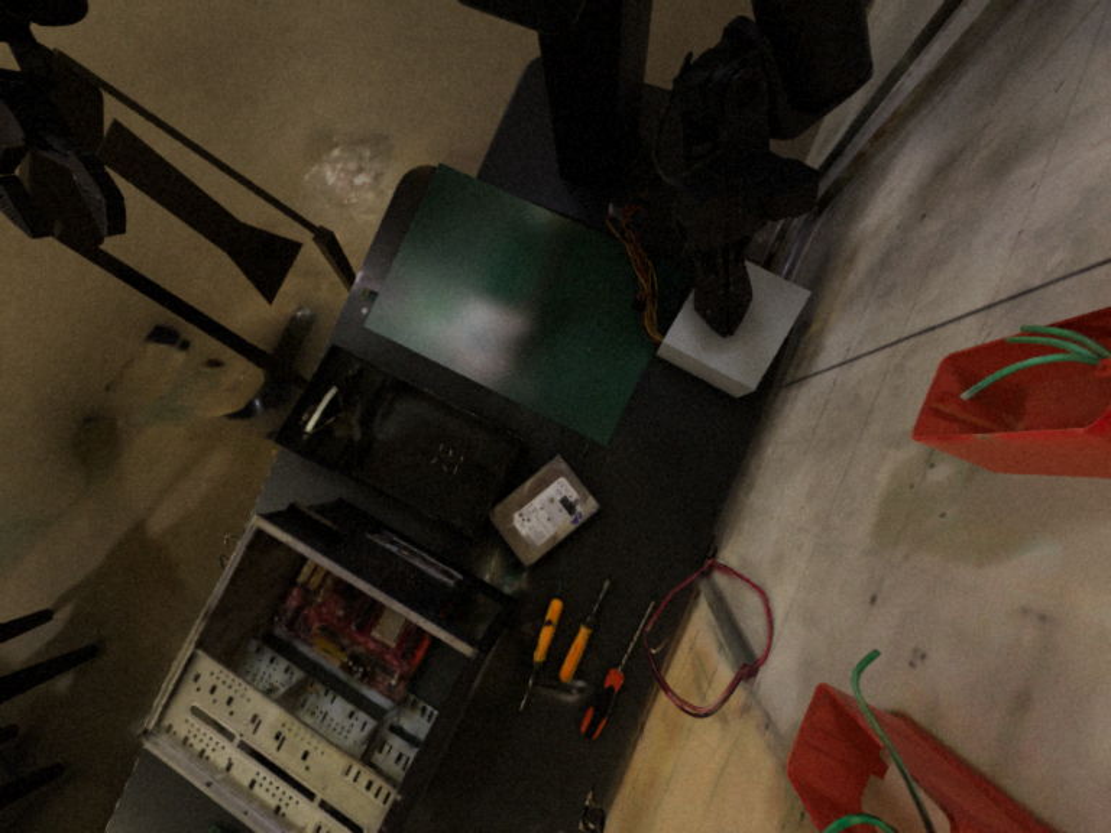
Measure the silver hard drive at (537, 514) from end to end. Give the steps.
Real size ~ 13.9 cm
Edges: (506, 540), (580, 481)
Apparent size = sqrt((580 - 506)**2 + (540 - 481)**2) = 95 px
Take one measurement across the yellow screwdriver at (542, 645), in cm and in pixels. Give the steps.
Real size ~ 16.8 cm
Edges: (521, 711), (558, 600)
Apparent size = sqrt((558 - 521)**2 + (711 - 600)**2) = 117 px
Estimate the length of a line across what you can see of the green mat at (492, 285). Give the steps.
Real size ~ 44.6 cm
Edges: (402, 243), (647, 360)
Apparent size = sqrt((647 - 402)**2 + (360 - 243)**2) = 272 px
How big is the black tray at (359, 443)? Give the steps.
Real size ~ 33.7 cm
Edges: (302, 392), (498, 490)
Apparent size = sqrt((498 - 302)**2 + (490 - 392)**2) = 219 px
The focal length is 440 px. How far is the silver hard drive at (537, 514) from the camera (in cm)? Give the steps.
Distance from the camera = focal length * real size / apparent size = 440 * 13.9 / 95 = 64.4 cm
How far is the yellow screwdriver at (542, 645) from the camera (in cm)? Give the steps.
Distance from the camera = focal length * real size / apparent size = 440 * 16.8 / 117 = 63.2 cm
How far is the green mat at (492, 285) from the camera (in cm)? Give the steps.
Distance from the camera = focal length * real size / apparent size = 440 * 44.6 / 272 = 72.1 cm
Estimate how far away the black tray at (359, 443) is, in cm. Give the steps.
Distance from the camera = focal length * real size / apparent size = 440 * 33.7 / 219 = 67.7 cm
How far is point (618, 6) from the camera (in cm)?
63.9
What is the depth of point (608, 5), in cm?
63.7
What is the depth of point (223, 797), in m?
0.509
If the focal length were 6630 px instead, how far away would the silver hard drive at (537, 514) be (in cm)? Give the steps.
Distance from the camera = focal length * real size / apparent size = 6630 * 13.9 / 95 = 970.1 cm
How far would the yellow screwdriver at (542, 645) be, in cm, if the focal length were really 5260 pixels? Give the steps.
Distance from the camera = focal length * real size / apparent size = 5260 * 16.8 / 117 = 755.3 cm
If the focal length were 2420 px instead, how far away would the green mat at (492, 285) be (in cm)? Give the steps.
Distance from the camera = focal length * real size / apparent size = 2420 * 44.6 / 272 = 396.8 cm
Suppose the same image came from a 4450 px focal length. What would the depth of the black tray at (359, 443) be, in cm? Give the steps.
Distance from the camera = focal length * real size / apparent size = 4450 * 33.7 / 219 = 684.8 cm
